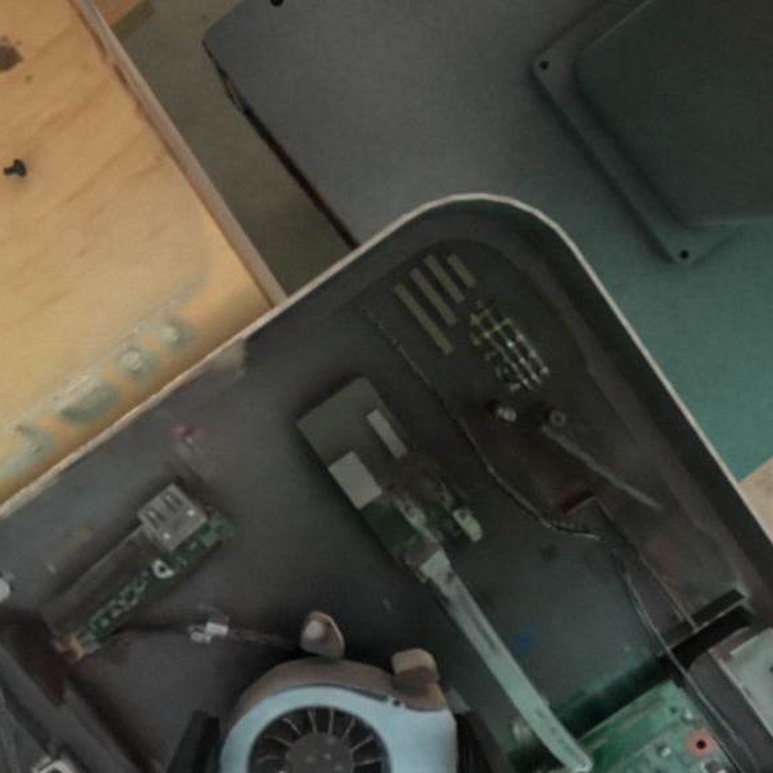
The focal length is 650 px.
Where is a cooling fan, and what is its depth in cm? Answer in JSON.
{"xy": [393, 757], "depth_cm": 15.7}
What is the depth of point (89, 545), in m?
0.175
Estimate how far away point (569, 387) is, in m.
0.172
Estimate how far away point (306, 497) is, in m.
0.175
